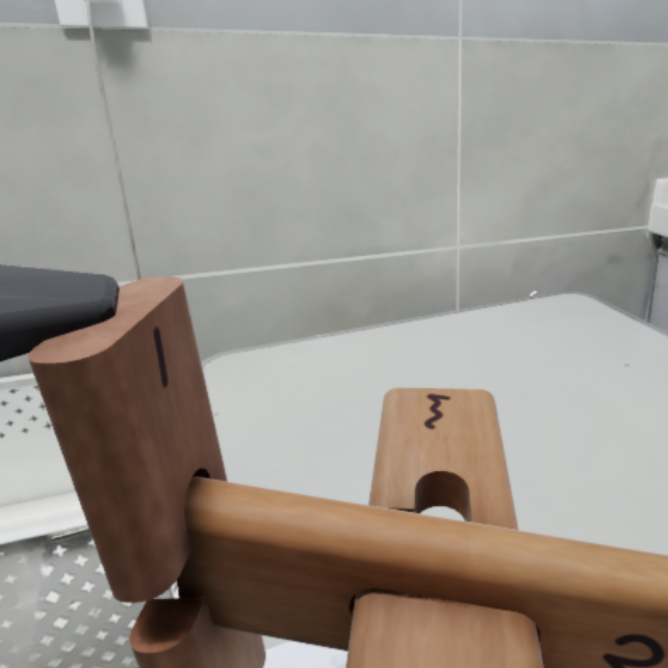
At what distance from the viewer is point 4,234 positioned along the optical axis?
708mm

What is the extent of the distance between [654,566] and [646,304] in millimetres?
1015

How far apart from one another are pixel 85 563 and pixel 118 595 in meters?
0.495

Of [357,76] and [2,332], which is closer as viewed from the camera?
[2,332]

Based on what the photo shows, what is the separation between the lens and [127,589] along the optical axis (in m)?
0.086

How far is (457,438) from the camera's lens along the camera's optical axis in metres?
0.117

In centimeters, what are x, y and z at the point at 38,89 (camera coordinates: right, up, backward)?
(-31.4, 27.9, -65.0)

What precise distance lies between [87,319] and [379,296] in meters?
0.752

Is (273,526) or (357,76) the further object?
(357,76)

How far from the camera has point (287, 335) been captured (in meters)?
0.821

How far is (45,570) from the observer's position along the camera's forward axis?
522 mm

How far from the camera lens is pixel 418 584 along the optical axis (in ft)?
0.277

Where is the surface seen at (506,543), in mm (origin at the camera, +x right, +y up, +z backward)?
(28, -32, -81)

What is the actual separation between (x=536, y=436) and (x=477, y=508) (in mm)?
433

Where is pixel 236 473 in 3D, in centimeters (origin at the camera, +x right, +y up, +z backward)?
(-7.2, -11.7, -50.2)

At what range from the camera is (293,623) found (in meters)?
0.097

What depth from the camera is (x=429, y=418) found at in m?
0.124

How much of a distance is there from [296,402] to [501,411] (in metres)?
0.217

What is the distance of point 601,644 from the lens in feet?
0.262

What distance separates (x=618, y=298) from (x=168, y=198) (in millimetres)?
762
